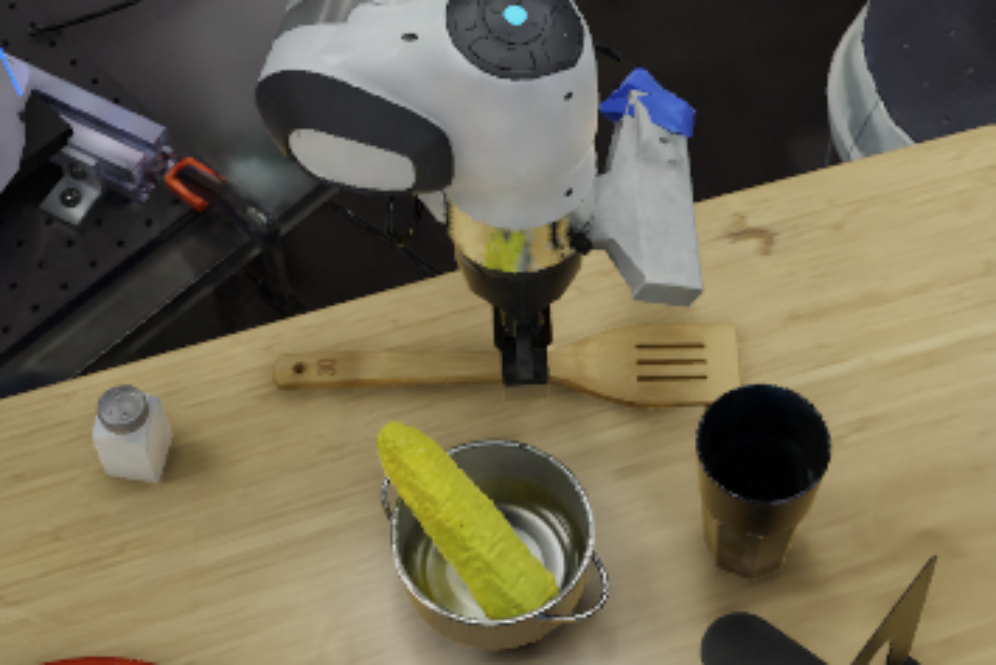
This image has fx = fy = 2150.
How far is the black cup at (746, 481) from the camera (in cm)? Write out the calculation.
True size ≈ 7.0 cm
Edge pixels: (699, 481), (822, 481)
Size in pixels = 822 − 699 = 123 px
Distance from the camera = focal length × true size / size in pixels = 2150 × 7.0 / 123 = 122.4 cm
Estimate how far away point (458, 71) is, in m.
1.070
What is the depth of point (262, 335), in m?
1.410
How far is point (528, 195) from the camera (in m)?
1.145
